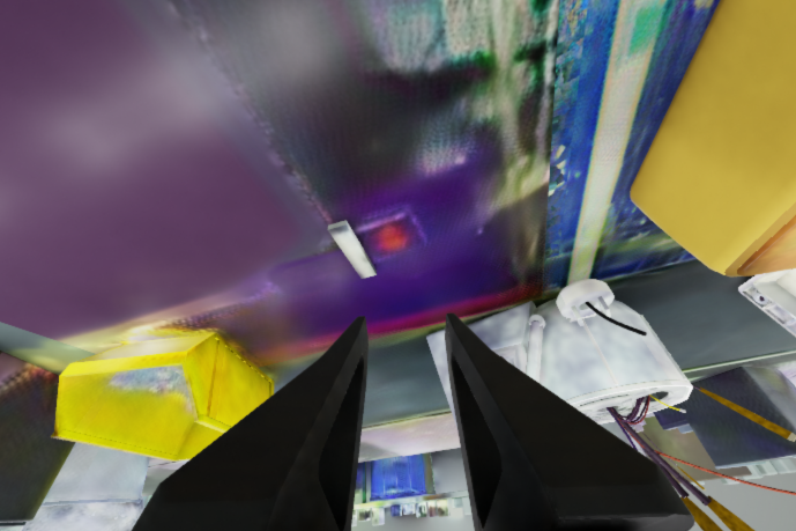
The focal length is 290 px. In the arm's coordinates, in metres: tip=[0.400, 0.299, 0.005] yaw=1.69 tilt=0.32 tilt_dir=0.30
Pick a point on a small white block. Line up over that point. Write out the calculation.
Small white block: at (367, 268)
Going straight down, the gripper lands at: (392, 192)
Error right in the image ≈ -0.023 m
Error up in the image ≈ -0.064 m
Image right, in the arm's axes = (cos(yaw), sin(yaw)) = (cos(1.69), sin(1.69)) = (-0.119, 0.993)
Image up, in the arm's axes = (-sin(yaw), cos(yaw)) = (-0.993, -0.119)
Move = error right · image right + error up · image up = -0.023 · (-0.119, 0.993) + (-0.064) · (-0.993, -0.119) = (0.066, -0.015) m
New position = tip + move = (0.400, 0.299) + (0.066, -0.015) = (0.466, 0.284) m
Length of the move = √(0.066² + (-0.015)²) = 0.068 m
Lined up already (within 0.02 m)? 0.068 ≥ 0.02, so no
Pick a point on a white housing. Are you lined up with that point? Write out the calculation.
White housing: at (590, 343)
Going straight down, the gripper lands at: (392, 192)
Error right in the image ≈ 0.141 m
Error up in the image ≈ -0.102 m
Image right, in the arm's axes = (cos(yaw), sin(yaw)) = (cos(1.69), sin(1.69)) = (-0.119, 0.993)
Image up, in the arm's axes = (-sin(yaw), cos(yaw)) = (-0.993, -0.119)
Move = error right · image right + error up · image up = 0.141 · (-0.119, 0.993) + (-0.102) · (-0.993, -0.119) = (0.085, 0.152) m
New position = tip + move = (0.400, 0.299) + (0.085, 0.152) = (0.485, 0.451) m
Length of the move = √(0.085² + 0.152²) = 0.174 m
Lined up (within 0.02 m)? 0.174 ≥ 0.02, so no
